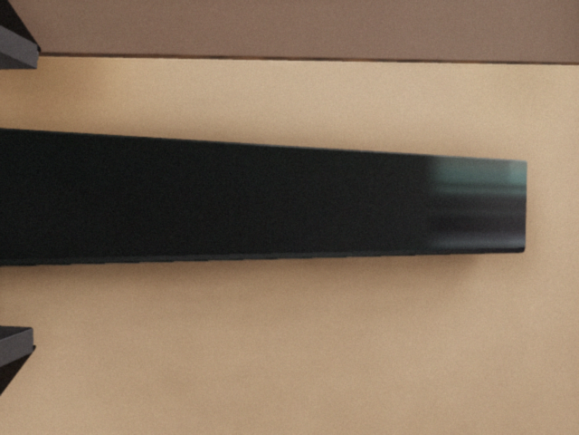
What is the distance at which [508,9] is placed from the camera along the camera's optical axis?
26.5 centimetres

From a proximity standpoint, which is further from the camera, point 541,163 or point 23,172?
point 541,163

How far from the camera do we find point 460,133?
10.04 inches

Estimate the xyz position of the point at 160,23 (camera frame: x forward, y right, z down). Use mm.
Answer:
(200, -44, -67)

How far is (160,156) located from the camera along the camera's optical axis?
0.177m

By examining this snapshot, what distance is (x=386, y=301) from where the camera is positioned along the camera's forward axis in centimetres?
24.1

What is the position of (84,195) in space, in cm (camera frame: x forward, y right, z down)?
(16.9, -5.9, -0.6)

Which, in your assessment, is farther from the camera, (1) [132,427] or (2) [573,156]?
(2) [573,156]

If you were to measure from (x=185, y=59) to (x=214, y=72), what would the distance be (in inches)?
0.45

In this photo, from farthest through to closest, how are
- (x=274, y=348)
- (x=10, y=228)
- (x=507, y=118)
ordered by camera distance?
(x=507, y=118) → (x=274, y=348) → (x=10, y=228)

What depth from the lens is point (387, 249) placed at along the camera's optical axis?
21.2cm

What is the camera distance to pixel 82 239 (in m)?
0.169

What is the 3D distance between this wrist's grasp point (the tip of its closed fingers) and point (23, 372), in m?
0.061

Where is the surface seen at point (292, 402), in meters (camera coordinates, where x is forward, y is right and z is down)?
(0.224, 0.001, 0.071)

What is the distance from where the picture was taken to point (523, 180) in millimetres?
239

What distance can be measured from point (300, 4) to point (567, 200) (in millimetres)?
162

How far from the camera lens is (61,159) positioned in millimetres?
166

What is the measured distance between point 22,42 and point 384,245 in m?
0.133

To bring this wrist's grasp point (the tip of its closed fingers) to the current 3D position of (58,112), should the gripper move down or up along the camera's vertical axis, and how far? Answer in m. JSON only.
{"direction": "up", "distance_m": 0.029}

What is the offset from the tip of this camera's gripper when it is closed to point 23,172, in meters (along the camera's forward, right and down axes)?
(0.005, 0.004, -0.007)

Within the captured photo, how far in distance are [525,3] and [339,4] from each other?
99 mm

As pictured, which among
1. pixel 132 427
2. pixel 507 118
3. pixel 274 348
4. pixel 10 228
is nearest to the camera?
pixel 10 228

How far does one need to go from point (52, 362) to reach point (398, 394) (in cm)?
13.8

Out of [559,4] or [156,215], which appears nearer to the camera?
[156,215]

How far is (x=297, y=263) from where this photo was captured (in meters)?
0.224

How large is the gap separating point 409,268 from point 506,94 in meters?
0.094
